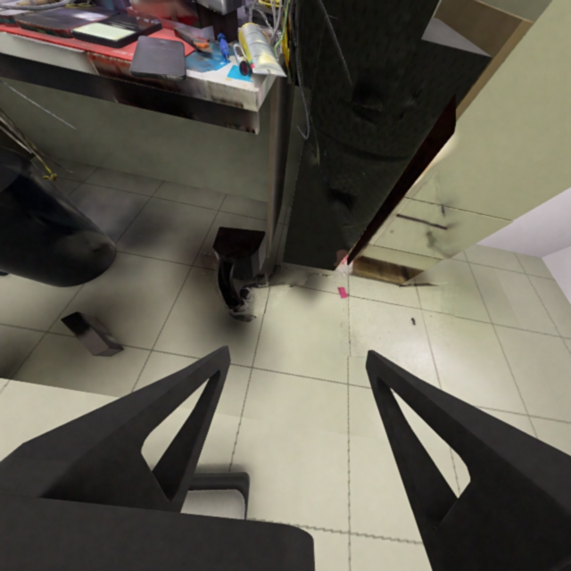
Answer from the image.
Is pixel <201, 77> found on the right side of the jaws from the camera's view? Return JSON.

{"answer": false}

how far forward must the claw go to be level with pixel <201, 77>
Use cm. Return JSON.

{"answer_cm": 28.0}

